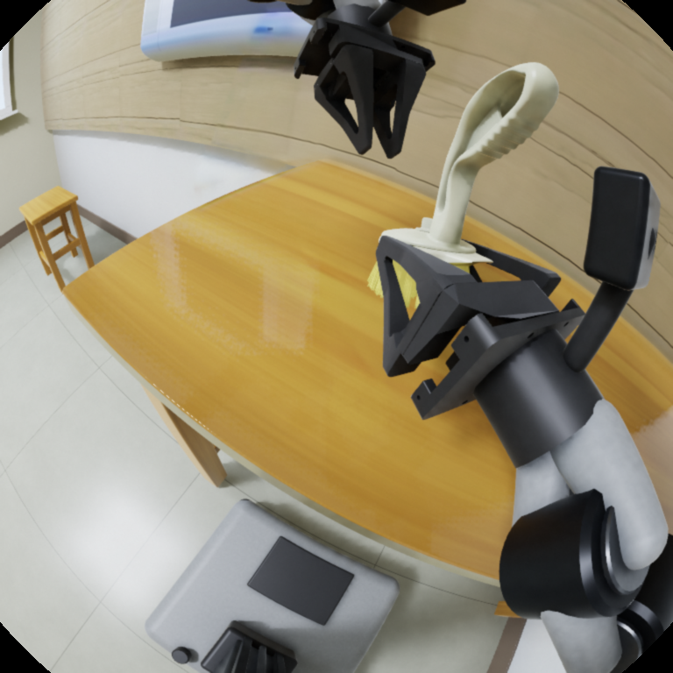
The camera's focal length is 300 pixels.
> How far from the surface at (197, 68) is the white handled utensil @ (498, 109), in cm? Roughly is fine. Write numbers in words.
ninety-four centimetres
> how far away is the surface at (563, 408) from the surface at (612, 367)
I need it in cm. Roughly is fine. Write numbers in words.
forty-three centimetres
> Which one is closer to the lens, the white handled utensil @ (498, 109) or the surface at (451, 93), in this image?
the white handled utensil @ (498, 109)
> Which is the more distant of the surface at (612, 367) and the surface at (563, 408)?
the surface at (612, 367)
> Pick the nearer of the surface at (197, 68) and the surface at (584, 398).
the surface at (584, 398)
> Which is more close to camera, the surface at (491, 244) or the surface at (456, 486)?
the surface at (456, 486)
